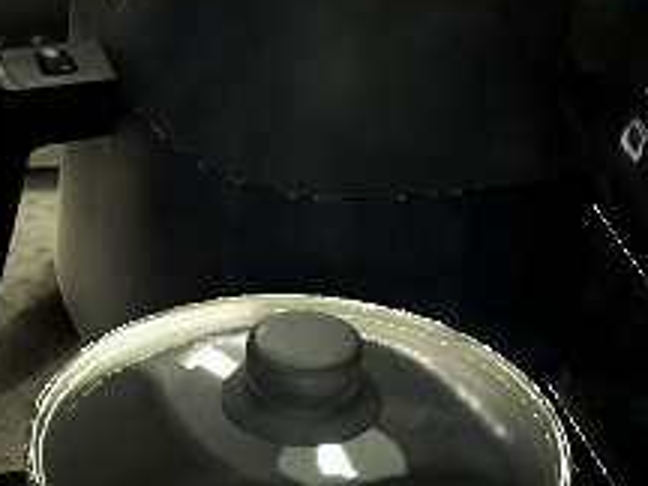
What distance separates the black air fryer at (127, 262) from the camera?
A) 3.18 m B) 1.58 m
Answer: B)
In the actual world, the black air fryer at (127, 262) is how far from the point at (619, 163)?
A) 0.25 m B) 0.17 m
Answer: A)
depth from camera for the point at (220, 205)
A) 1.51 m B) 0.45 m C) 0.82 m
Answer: A)
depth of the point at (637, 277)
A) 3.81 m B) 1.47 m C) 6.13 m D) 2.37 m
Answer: B)
